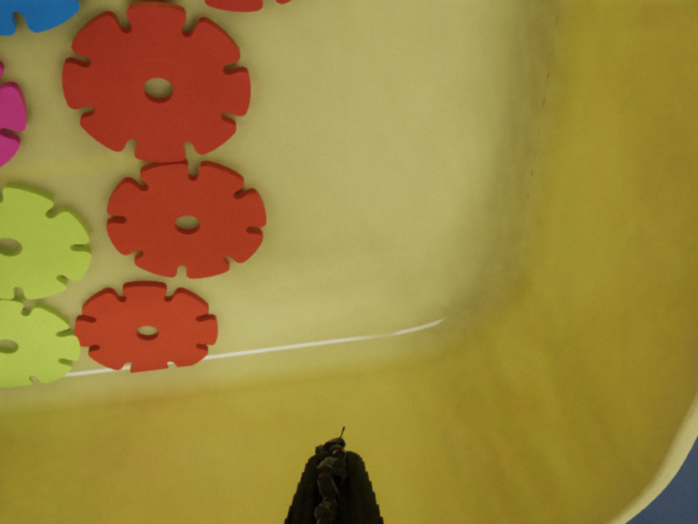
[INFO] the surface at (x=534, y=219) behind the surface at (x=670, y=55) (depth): 60 millimeters
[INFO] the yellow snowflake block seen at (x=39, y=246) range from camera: 174 millimeters
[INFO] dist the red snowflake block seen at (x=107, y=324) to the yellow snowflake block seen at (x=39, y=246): 28 millimeters
